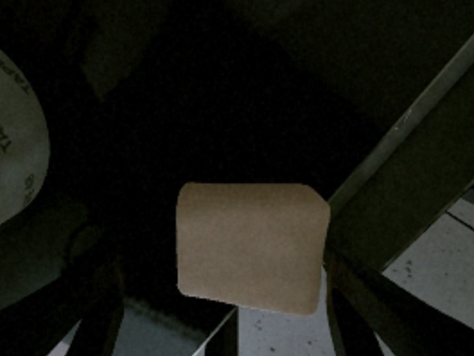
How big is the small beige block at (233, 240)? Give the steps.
Real span ≈ 4.9 cm
Opposite edges: (178, 234), (322, 252)
Apparent span = √((322 - 178)² + (252 - 234)²) = 145 px
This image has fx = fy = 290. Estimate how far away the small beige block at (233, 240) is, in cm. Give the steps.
Depth = focal length · real span / apparent span = 290 · 4.9 / 145 = 9.8 cm
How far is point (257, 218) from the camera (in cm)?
9.5
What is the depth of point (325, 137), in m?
0.109
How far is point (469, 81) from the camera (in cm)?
35.9
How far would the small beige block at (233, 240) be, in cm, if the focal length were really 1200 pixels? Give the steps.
Depth = focal length · real span / apparent span = 1200 · 4.9 / 145 = 40.6 cm
